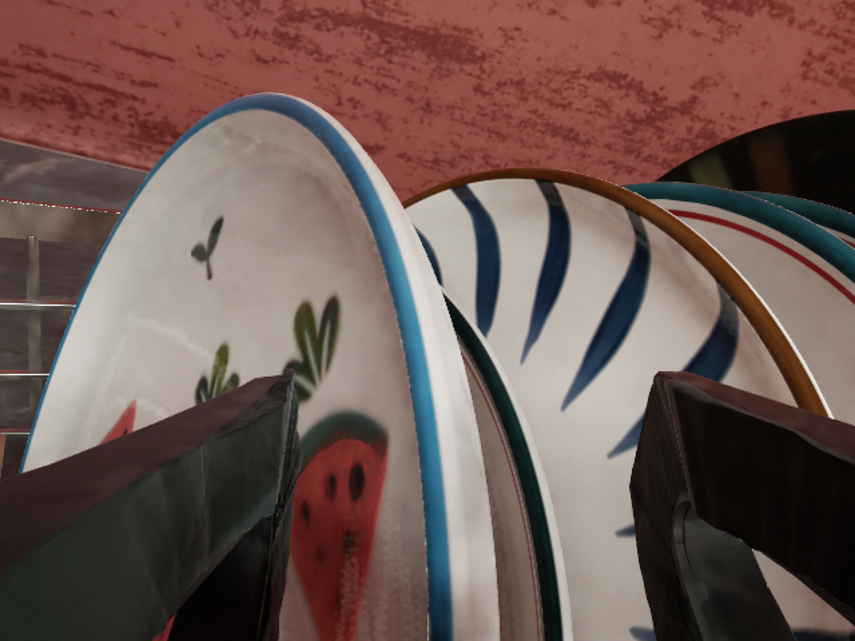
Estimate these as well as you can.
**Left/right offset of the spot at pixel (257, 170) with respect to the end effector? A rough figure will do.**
left 0.04 metres

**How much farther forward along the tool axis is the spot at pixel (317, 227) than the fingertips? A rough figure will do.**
0.06 metres

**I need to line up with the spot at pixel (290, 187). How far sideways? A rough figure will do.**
left 0.03 metres

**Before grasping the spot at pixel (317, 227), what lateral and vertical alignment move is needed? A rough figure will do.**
left 0.02 metres; up 0.00 metres

